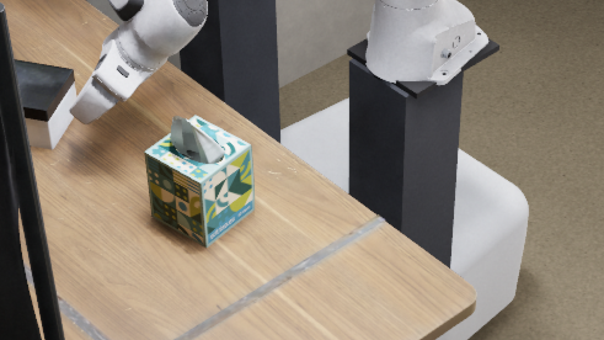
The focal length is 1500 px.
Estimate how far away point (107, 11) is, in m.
3.42
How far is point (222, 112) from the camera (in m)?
2.48
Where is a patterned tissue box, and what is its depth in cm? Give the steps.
Pixel: (194, 212)
Edge pixels: (147, 149), (252, 210)
Size in the image = √((252 - 147)² + (210 - 149)²) = 121 px
Actual size ≈ 19.2 cm
Depth = focal length × actual size / size in the image = 1500 × 19.2 / 121 = 238.0 cm
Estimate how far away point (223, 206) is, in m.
2.23
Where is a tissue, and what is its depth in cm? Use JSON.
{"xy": [207, 150], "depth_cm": 217.4}
